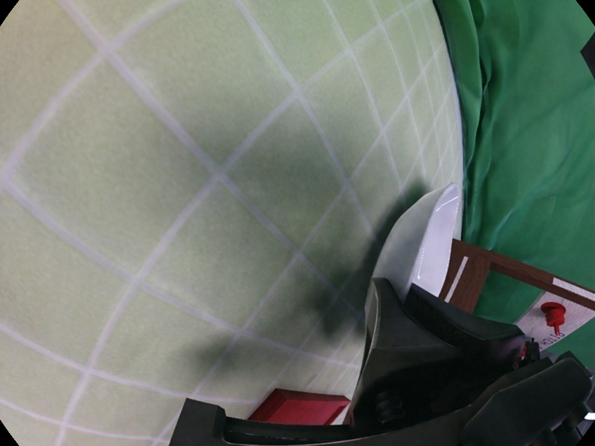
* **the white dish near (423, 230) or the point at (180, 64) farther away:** the white dish near (423, 230)
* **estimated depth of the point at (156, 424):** 6.9 centimetres
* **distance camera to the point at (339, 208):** 10.8 centimetres
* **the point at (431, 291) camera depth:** 19.7 centimetres
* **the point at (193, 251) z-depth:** 6.8 centimetres
